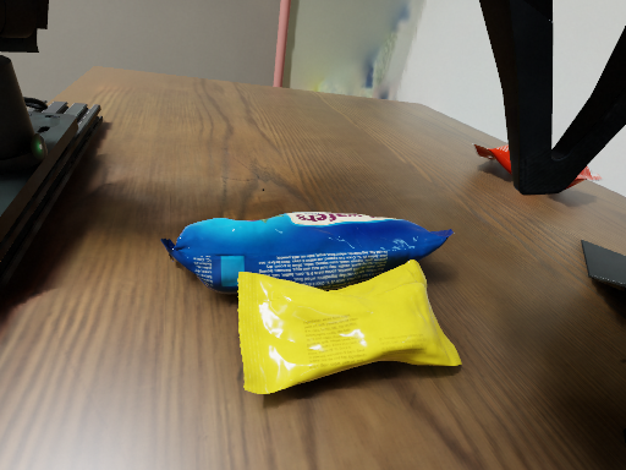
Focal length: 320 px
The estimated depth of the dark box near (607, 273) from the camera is 0.29 m.
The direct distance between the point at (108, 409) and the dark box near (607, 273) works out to 0.39 m.
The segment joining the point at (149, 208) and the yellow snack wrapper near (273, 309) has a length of 0.16 m.
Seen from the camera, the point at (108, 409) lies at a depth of 0.13 m.
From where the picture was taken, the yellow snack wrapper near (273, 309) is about 0.16 m away.
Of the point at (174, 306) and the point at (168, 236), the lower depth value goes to the point at (174, 306).
